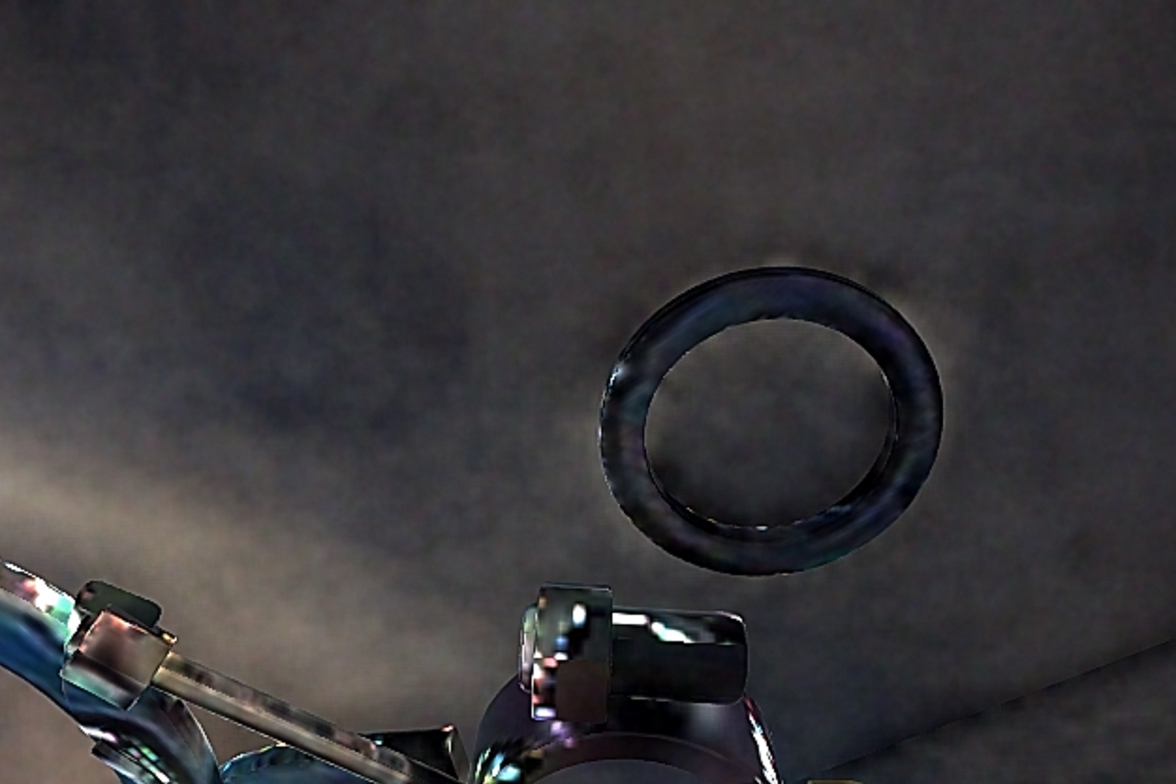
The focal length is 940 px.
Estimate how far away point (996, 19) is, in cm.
11.0
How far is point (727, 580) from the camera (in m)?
0.145
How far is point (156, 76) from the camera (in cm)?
11.4
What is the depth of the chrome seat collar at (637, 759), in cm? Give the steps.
True size ≈ 2.8 cm
Opposite edges: (471, 759), (777, 759)
Apparent size = 777 - 471 = 306 px
Distance = focal length * true size / apparent size = 940 * 2.8 / 306 = 8.6 cm
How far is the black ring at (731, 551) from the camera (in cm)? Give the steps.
True size ≈ 4.6 cm
Opposite edges: (599, 422), (942, 422)
Apparent size = 942 - 599 = 343 px
Distance = focal length * true size / apparent size = 940 * 4.6 / 343 = 12.6 cm
